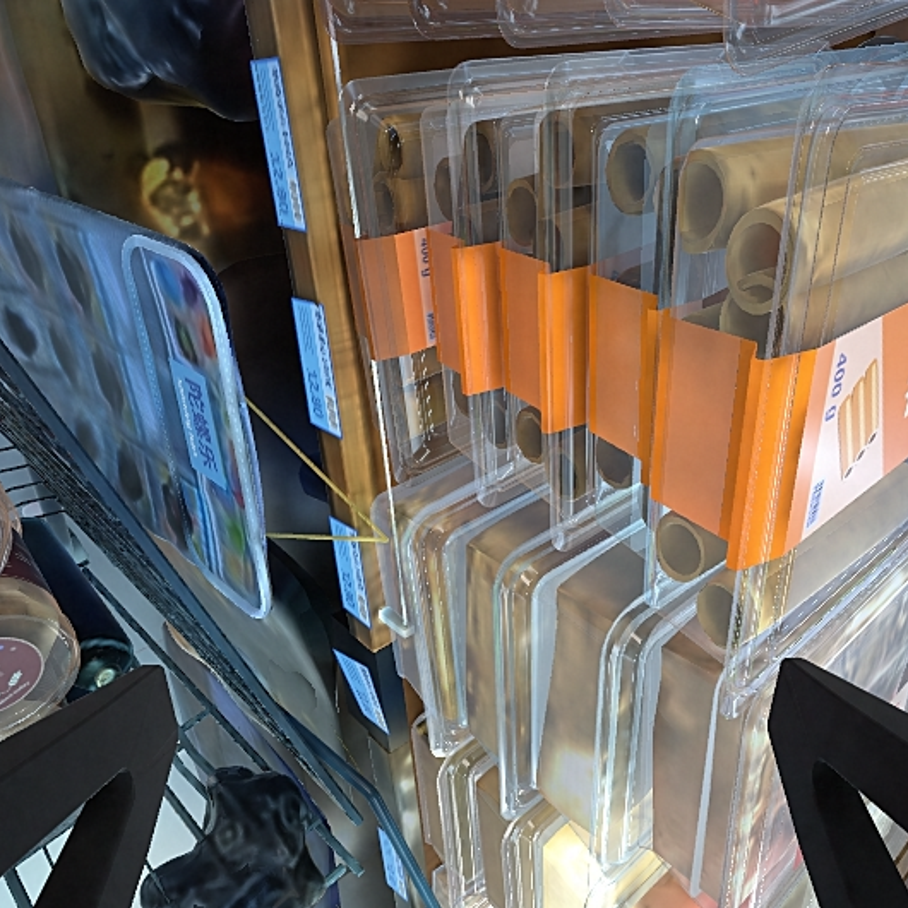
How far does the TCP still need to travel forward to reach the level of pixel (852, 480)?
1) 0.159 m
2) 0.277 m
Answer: 1
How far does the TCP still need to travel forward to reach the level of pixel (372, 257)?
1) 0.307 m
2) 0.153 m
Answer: 1
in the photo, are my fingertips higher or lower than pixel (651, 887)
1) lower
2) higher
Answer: 2
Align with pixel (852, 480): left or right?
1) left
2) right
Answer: 2
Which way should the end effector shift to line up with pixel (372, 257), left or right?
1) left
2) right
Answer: 1
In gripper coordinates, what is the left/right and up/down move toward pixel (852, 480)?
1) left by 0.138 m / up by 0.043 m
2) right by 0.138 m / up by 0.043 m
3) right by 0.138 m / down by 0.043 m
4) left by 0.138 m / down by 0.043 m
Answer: 3
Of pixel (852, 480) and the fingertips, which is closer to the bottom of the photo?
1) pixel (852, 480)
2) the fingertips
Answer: 2
